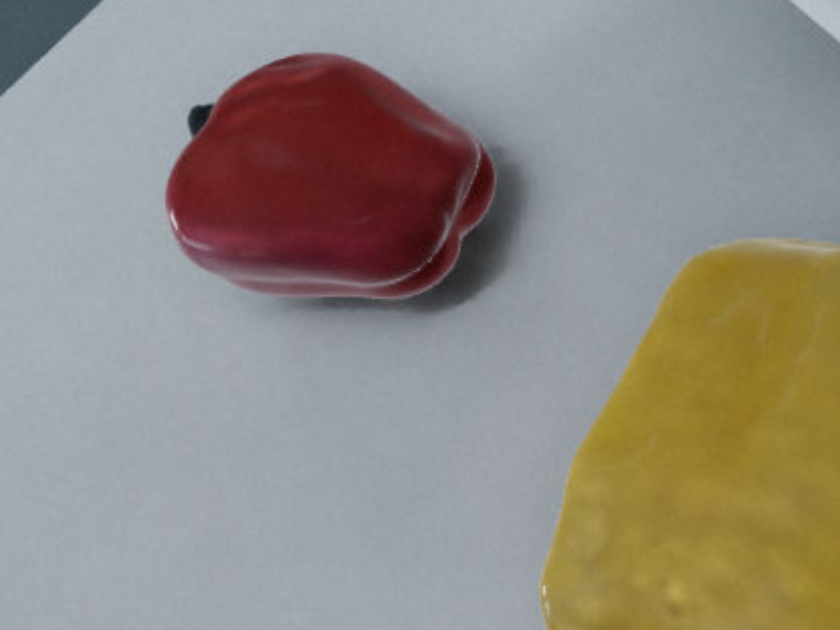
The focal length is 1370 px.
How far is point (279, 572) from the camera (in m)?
0.345
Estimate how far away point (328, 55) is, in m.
0.345
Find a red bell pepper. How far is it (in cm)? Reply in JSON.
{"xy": [297, 192], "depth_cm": 31.4}
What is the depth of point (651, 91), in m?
0.333
